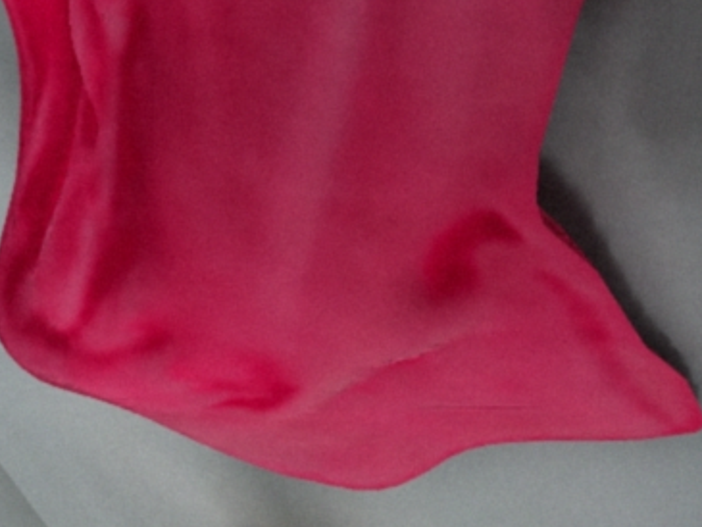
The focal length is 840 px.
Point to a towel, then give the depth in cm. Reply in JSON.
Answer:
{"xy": [397, 43], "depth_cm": 10.7}

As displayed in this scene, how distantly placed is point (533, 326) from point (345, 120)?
4.4 centimetres

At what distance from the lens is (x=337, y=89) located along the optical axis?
4.33 inches

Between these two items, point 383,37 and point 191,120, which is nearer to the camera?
point 383,37

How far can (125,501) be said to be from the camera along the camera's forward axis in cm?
41.6

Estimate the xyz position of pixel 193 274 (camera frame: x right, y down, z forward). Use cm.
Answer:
(-2.5, 0.2, 13.2)

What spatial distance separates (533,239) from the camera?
120 mm

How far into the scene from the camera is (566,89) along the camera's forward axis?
12.6 cm

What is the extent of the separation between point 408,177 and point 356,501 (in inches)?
6.25

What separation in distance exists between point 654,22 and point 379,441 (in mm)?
103

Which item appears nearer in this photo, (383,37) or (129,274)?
(383,37)

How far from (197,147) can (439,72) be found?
0.042m

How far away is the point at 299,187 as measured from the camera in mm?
119

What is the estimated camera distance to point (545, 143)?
0.135 meters

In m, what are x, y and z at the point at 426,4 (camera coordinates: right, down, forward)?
(0.009, -0.031, 0.102)

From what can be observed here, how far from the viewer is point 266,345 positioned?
13.9 cm

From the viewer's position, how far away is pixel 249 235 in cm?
12.7
